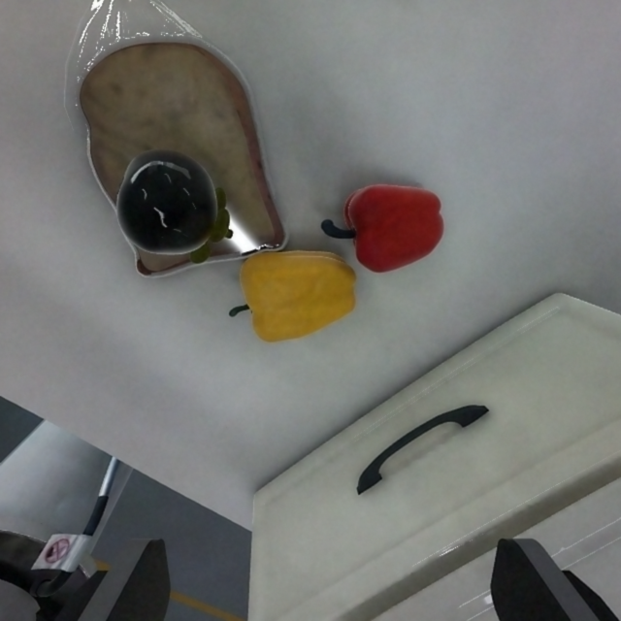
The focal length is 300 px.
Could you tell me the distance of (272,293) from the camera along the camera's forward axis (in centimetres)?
20.9

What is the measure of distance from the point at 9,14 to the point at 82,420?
0.312 m

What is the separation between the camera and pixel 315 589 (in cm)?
23.4

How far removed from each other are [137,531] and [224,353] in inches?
64.71

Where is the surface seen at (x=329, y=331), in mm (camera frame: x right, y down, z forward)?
(18, 20, 292)

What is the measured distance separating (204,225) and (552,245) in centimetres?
31.7

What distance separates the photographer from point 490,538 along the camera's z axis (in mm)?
199

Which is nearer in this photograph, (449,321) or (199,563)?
(449,321)

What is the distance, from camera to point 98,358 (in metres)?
0.272

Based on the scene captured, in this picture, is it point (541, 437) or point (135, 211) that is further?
point (541, 437)

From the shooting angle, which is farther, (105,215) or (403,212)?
(105,215)

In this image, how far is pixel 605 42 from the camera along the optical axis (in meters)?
0.231

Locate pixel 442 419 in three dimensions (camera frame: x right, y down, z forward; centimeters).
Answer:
(11.0, 9.1, 24.8)

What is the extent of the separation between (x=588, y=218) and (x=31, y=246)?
0.484 metres

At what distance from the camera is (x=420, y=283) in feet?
0.937

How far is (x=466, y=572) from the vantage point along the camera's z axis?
183 millimetres

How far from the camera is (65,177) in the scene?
21.8 cm

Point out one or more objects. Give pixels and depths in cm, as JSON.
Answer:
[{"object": "red bell pepper", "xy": [397, 216], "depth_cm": 20.2}, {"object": "yellow bell pepper", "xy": [308, 277], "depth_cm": 21.2}, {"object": "glossy black round fruit", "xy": [178, 220], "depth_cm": 17.2}]
